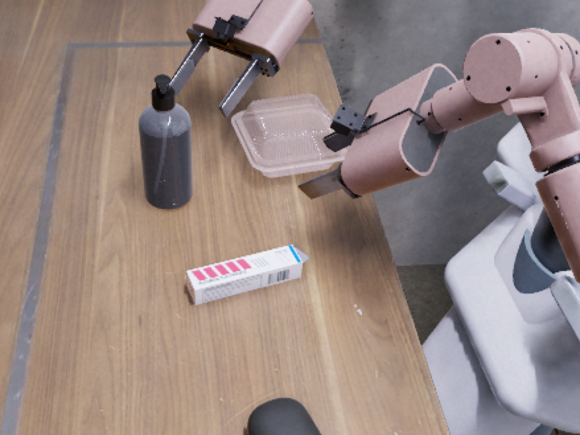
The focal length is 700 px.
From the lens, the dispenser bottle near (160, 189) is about 94.8 centimetres away.
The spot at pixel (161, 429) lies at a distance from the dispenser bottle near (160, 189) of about 34.6 centimetres.
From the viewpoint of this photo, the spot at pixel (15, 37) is 130.5 centimetres away.
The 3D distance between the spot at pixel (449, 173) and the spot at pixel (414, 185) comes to 10.0 centimetres.
